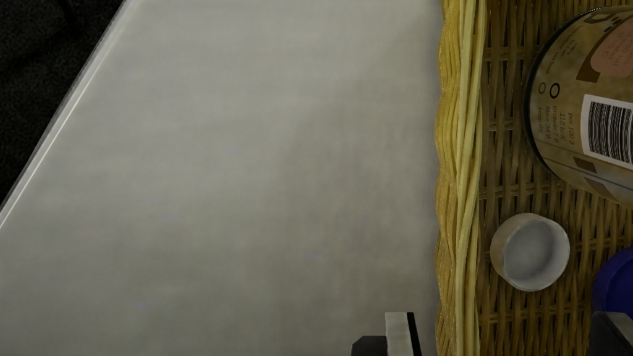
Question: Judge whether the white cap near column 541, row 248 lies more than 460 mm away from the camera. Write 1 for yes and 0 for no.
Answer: 0

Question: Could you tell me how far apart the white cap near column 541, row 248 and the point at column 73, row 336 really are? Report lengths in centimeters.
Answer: Looks like 18.4 cm.

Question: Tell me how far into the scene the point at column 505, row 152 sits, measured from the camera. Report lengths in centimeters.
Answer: It's roughly 29.3 cm from the lens.

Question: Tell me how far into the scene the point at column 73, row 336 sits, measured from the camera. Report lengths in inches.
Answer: 10.6 in from the camera.

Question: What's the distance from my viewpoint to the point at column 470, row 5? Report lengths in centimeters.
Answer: Somewhere near 21.3 cm.

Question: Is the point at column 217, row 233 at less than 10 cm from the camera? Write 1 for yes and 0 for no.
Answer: 0

